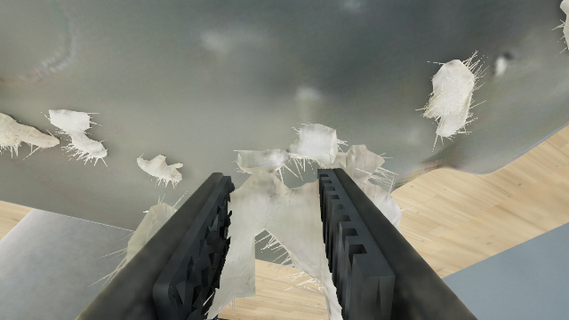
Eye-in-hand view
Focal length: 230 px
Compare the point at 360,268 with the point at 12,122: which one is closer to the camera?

The point at 360,268.

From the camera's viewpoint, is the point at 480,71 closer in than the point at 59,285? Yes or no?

Yes.

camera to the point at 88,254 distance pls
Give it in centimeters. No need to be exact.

~28 cm.

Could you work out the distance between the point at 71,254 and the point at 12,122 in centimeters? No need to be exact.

~24 cm.

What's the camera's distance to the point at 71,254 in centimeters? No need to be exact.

~27 cm.

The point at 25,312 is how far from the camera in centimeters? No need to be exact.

~23 cm.

